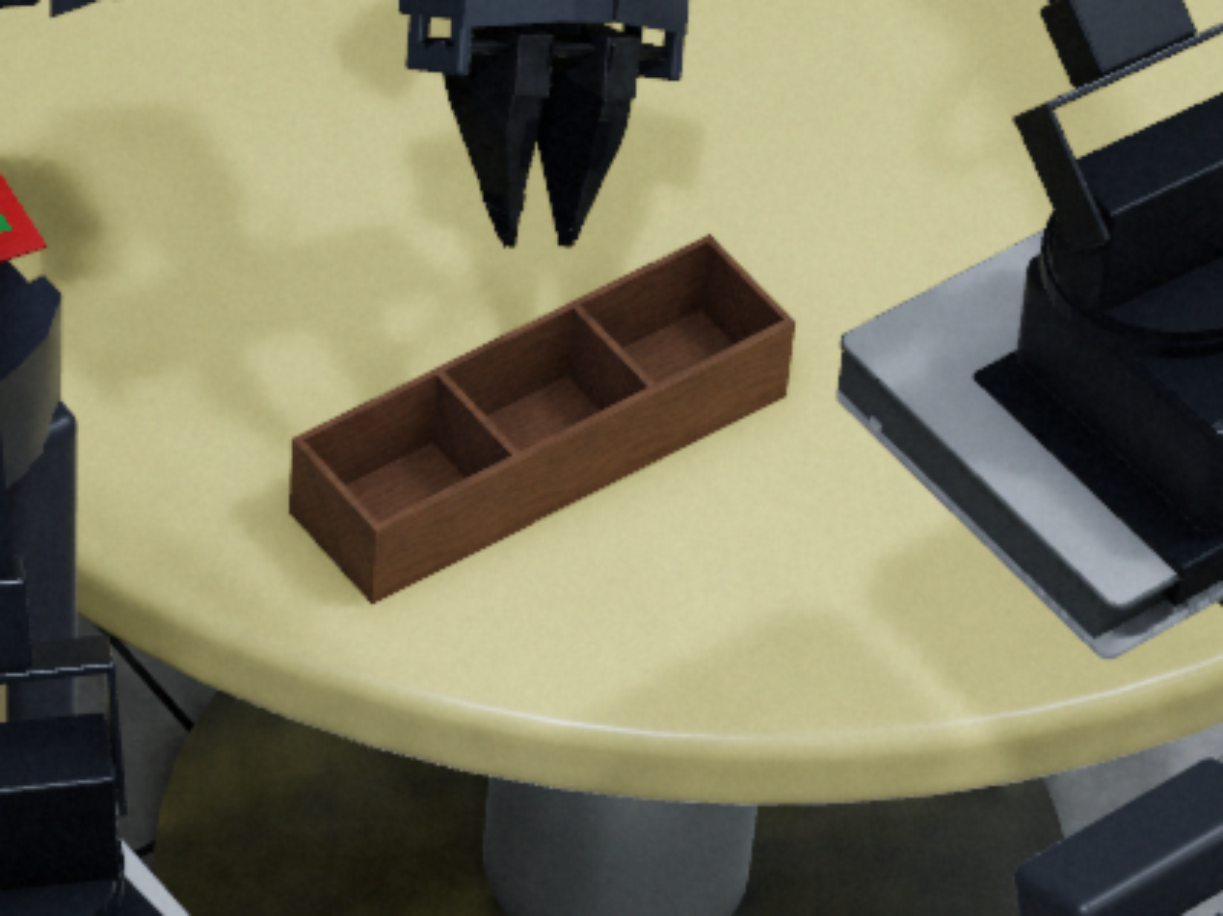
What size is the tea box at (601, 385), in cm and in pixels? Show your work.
Real span ≈ 25.3 cm
Edges: (306, 533), (774, 299)
Apparent span = √((774 - 306)² + (533 - 299)²) = 523 px
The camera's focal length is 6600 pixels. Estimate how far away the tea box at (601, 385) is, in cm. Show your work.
Depth = focal length × real span / apparent span = 6600 × 25.3 / 523 = 319.3 cm
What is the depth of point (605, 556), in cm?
306.1
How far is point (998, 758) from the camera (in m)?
3.022
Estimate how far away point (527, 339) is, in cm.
308.4
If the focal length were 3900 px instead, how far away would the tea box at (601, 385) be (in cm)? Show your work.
Depth = focal length × real span / apparent span = 3900 × 25.3 / 523 = 188.7 cm
